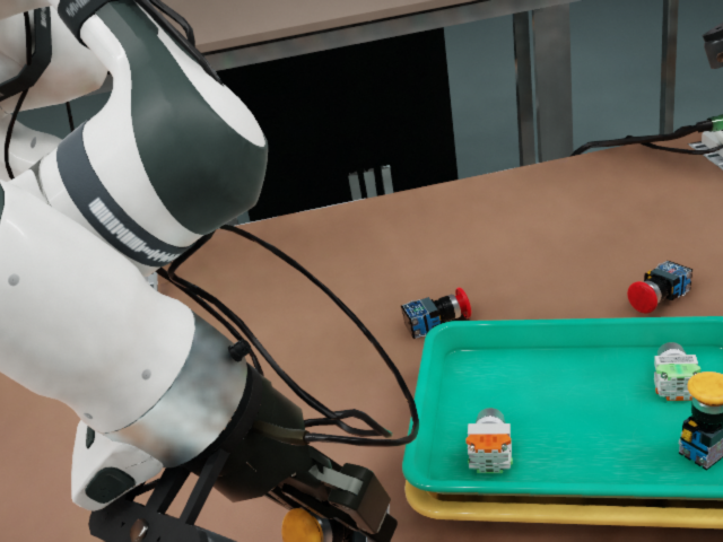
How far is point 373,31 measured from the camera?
1.710 meters

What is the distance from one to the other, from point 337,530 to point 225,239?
0.785m

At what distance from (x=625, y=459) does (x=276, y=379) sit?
0.408 metres

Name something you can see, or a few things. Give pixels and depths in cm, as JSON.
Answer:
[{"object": "red button", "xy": [423, 316], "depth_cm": 101.8}, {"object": "green button", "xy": [668, 357], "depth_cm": 83.3}, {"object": "yellow button", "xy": [707, 421], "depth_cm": 72.4}]

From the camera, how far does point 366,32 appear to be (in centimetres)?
170.8

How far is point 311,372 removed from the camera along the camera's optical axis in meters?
1.003

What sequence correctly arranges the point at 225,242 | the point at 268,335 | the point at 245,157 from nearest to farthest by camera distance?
1. the point at 245,157
2. the point at 268,335
3. the point at 225,242

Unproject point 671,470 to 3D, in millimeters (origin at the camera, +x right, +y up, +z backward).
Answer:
(270, -174, -749)

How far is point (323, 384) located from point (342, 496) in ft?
1.443

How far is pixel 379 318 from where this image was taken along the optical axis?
1077mm

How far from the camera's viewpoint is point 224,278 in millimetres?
1223

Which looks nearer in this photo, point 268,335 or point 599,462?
point 599,462

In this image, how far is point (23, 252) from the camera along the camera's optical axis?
42.1 cm

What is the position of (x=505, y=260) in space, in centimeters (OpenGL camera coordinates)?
(19.3, 1.4, -115.4)

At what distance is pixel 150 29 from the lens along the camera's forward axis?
512 mm

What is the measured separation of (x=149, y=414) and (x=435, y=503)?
0.355 meters

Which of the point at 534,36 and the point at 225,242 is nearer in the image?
the point at 225,242

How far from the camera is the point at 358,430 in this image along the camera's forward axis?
24.71 inches
